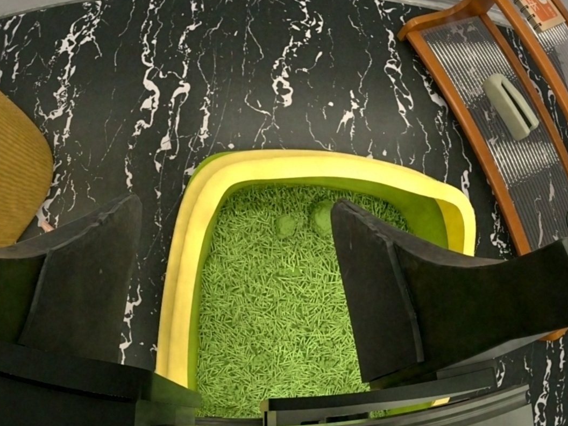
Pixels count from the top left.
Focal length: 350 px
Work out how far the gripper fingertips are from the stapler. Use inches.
18 inches
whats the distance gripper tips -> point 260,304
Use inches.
10 inches
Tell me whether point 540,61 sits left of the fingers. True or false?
False
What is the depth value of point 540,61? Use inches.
11 inches
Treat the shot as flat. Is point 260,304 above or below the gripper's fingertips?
Below
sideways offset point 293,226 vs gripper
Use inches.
Right by 2 inches
